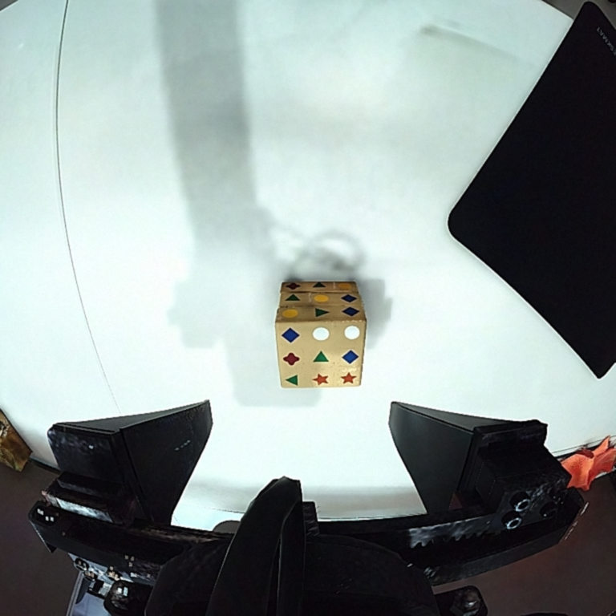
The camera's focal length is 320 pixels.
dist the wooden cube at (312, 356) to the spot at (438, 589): 0.46 m
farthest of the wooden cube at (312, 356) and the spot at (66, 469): the wooden cube at (312, 356)
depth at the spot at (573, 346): 0.28 m
